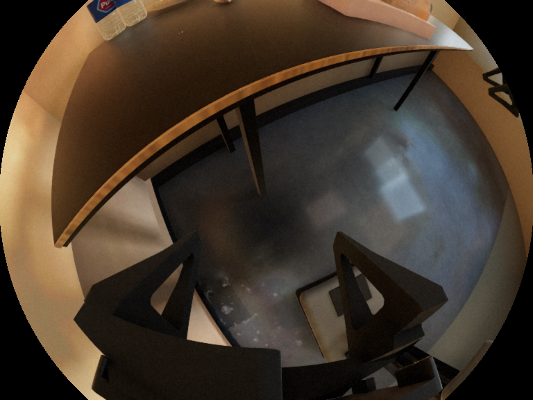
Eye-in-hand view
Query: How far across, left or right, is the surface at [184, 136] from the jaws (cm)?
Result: 6.1 cm left
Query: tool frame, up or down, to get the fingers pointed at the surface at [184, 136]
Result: up
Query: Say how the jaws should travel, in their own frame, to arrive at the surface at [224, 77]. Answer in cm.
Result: 3.3 cm left, then 10.1 cm up, then 6.5 cm forward
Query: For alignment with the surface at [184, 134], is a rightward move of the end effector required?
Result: no
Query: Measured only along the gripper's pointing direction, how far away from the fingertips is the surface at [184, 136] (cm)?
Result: 4.3 cm
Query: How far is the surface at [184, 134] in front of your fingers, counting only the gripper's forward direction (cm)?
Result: 4.2 cm
